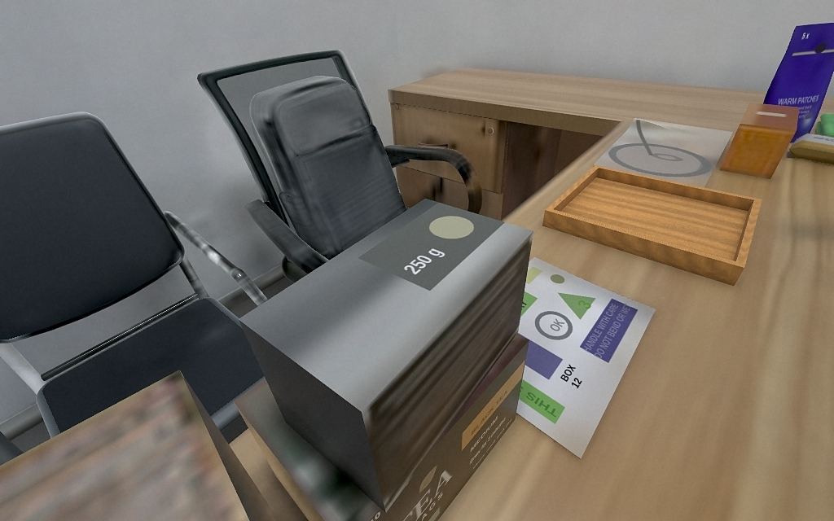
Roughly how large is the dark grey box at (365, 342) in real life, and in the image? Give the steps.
Real size ~ 14.6 cm
Edge pixels: (299, 434), (463, 210)
Size in the image = sqrt((463 - 299)**2 + (434 - 210)**2) = 278 px
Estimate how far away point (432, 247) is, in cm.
19.5
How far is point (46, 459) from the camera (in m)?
0.13
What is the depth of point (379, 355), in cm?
13.9
